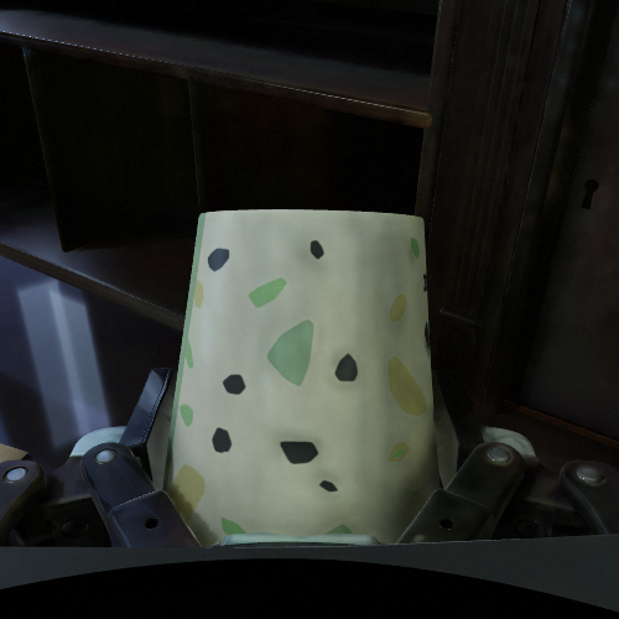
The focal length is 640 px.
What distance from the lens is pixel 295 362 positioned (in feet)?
0.463

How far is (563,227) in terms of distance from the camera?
248 millimetres

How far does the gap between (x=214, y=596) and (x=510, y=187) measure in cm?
24.2

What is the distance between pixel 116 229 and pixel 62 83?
10.4cm

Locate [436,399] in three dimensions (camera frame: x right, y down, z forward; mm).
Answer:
(36, 25, 181)

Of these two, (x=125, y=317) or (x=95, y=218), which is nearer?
(x=125, y=317)

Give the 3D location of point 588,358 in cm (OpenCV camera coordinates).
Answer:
(11.5, 2.0, 26.6)

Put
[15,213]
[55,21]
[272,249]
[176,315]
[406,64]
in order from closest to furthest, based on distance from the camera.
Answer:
[272,249], [406,64], [176,315], [55,21], [15,213]

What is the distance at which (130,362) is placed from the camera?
1.071ft

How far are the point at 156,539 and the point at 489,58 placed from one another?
189 mm

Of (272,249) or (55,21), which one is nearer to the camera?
(272,249)

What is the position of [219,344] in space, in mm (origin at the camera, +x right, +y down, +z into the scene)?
(-21, 8, 148)

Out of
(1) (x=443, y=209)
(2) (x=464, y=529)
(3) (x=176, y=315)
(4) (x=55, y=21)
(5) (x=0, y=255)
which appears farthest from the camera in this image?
(5) (x=0, y=255)

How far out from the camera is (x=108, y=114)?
1.345ft

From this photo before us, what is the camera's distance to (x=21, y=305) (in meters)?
0.370

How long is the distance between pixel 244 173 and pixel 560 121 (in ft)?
0.576

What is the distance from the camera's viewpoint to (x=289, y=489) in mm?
140

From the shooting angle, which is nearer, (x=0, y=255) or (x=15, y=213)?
(x=0, y=255)

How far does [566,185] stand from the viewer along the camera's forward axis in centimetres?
26.5

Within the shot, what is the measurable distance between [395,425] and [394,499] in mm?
17

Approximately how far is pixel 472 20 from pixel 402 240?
116 millimetres

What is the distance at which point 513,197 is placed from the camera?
0.796 ft

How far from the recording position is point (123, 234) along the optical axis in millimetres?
440
